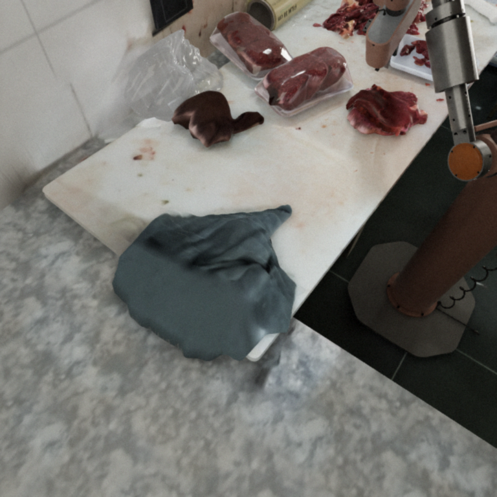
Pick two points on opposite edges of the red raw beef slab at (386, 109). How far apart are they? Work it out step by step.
True size ≈ 18.0 cm
Edges: (347, 101), (427, 118)
Size in pixels = √((427 - 347)² + (118 - 101)²) = 82 px
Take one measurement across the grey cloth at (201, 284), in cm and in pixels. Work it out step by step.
True size ≈ 29.5 cm
Edges: (113, 288), (294, 281)
Size in pixels = √((294 - 113)² + (288 - 281)²) = 181 px
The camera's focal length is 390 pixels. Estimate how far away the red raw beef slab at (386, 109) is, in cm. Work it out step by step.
Depth = focal length × true size / size in pixels = 390 × 18.0 / 82 = 85.6 cm
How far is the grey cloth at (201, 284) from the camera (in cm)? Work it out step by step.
Depth = focal length × true size / size in pixels = 390 × 29.5 / 181 = 63.6 cm
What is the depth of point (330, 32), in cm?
105.5
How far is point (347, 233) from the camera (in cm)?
70.7
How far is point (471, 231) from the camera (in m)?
1.126
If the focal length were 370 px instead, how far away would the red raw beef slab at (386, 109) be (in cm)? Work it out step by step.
Depth = focal length × true size / size in pixels = 370 × 18.0 / 82 = 81.2 cm
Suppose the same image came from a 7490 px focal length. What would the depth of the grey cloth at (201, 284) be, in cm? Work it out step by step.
Depth = focal length × true size / size in pixels = 7490 × 29.5 / 181 = 1220.7 cm
